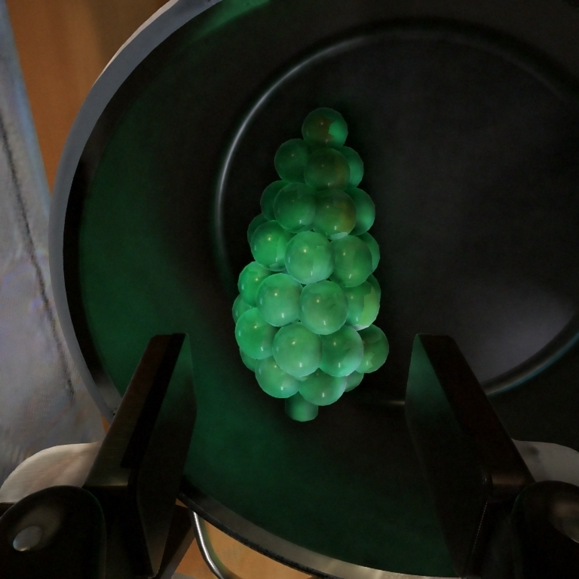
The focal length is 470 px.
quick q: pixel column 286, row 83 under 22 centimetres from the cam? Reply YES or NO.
YES

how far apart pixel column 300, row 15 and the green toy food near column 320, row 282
5.6 centimetres

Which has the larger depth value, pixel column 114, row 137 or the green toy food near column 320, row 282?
the green toy food near column 320, row 282

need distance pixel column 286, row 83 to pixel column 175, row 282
6.2 centimetres

